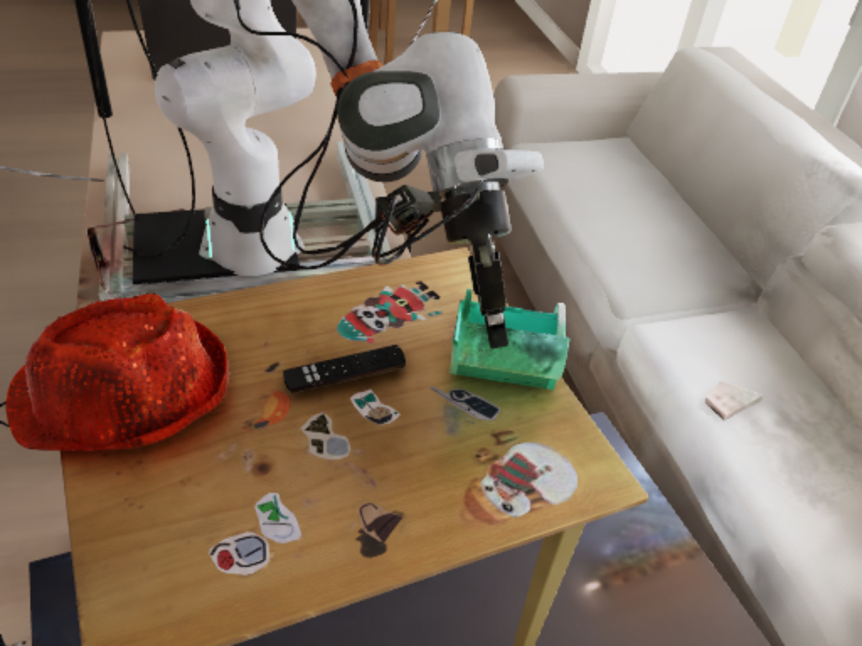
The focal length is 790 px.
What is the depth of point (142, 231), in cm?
146.6
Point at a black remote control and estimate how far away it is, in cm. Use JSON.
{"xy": [337, 369], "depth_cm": 99.3}
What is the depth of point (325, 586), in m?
0.789
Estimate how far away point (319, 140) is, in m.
1.850
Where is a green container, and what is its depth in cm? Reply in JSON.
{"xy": [539, 354], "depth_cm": 90.1}
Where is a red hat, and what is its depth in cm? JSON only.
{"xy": [135, 386], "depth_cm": 87.7}
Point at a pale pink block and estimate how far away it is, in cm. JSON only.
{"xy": [738, 402], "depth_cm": 174.5}
